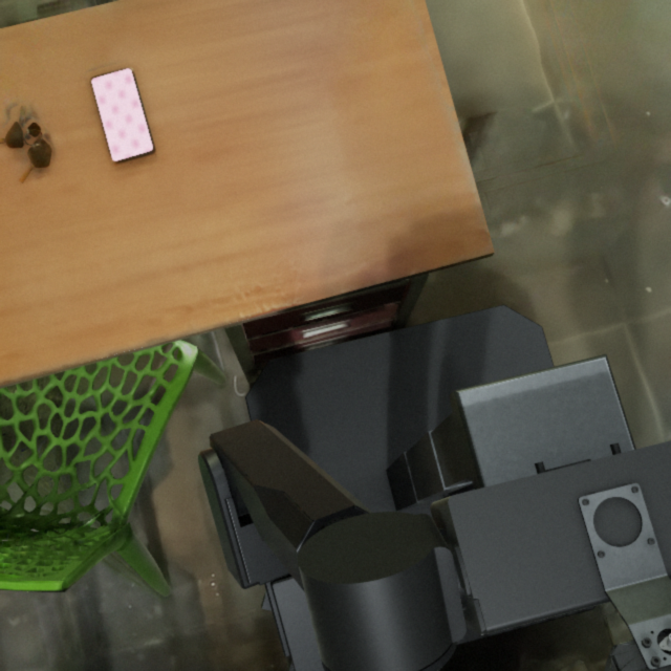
I need to know which is nearer the camera, point (296,147) or the dark red drawer @ (320,327). Answer: point (296,147)
Of point (631,197) and the pink spotted phone @ (125,131), is the latter farther from the camera? True or false? Answer: false
depth of the green chair @ (44,554)
(in meters) Answer: roughly 1.49 meters
Work out how far point (305,648) is from the camera's viewpoint. (in meters) Answer: roughly 1.14 meters
